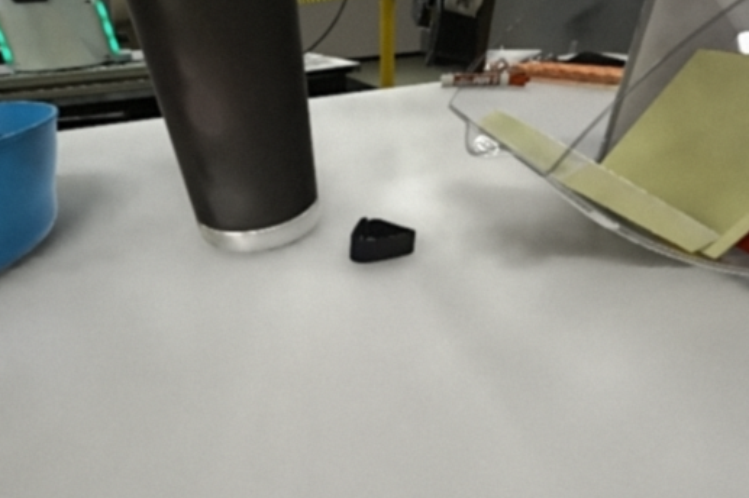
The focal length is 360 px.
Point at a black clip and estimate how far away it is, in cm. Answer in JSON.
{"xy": [360, 252], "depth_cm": 17.4}
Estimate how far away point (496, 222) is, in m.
0.204
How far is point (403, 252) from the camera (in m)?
0.177
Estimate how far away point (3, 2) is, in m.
0.504
